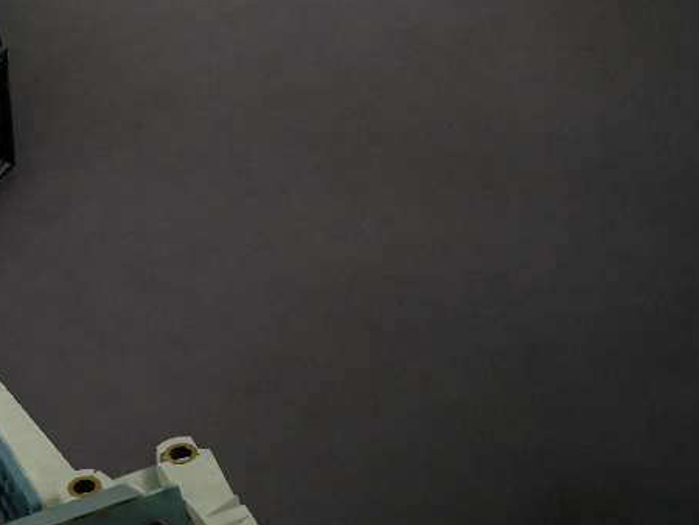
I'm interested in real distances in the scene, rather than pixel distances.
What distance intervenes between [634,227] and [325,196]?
89 mm

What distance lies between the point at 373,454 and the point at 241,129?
5.08 inches

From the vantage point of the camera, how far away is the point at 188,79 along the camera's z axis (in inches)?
28.12

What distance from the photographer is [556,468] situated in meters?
0.618

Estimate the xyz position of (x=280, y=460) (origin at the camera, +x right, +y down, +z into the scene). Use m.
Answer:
(-0.018, 0.051, 0.610)

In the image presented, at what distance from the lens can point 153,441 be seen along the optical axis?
0.611 m

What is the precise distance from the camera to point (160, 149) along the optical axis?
691mm

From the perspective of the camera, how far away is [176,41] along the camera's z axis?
72.7cm

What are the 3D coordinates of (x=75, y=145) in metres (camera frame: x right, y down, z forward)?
(-0.080, -0.034, 0.689)

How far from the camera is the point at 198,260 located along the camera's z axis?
25.97 inches

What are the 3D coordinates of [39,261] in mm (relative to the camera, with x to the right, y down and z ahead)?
(-86, 0, 653)

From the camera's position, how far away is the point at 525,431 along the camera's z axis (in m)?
0.626

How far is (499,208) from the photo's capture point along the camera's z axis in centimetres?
68.6

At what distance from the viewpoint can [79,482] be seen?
41.3 cm

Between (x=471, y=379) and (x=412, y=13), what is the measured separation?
0.511 ft

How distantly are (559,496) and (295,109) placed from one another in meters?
0.160
